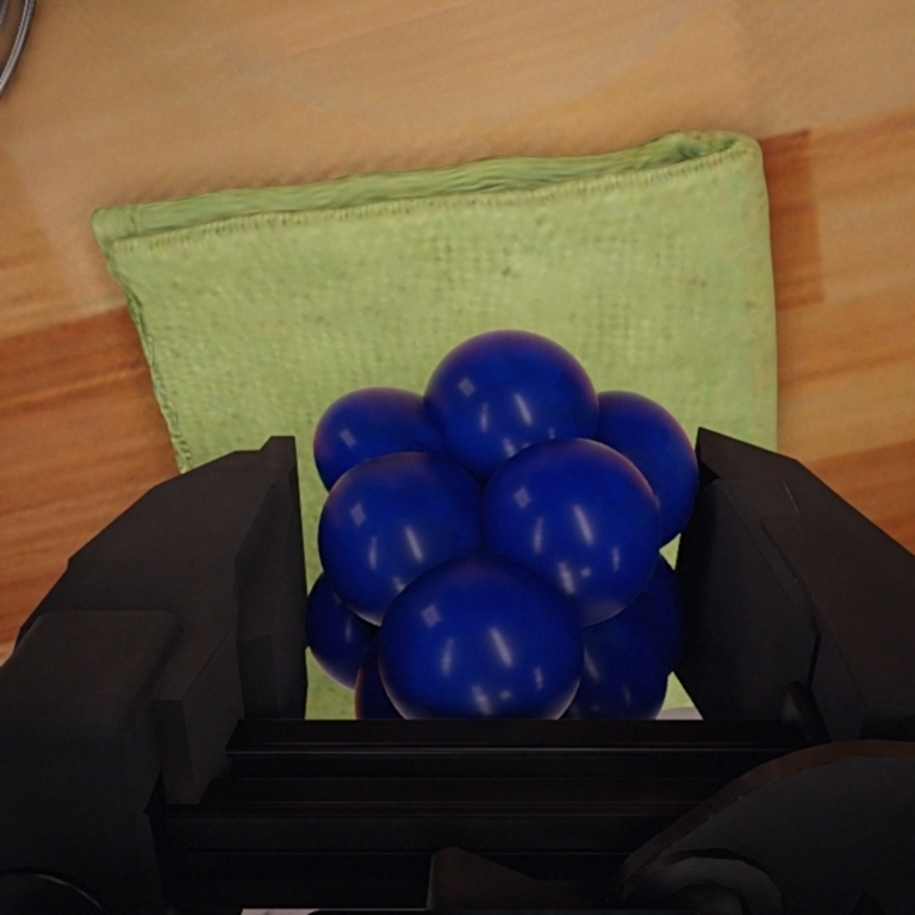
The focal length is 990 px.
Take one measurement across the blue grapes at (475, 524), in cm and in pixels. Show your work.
Physical size ≈ 3.7 cm
Endpoints: (318, 524), (685, 524)
Apparent size = 685 − 318 = 367 px
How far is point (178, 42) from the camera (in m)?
0.15
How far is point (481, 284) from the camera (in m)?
0.15
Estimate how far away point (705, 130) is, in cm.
15.2
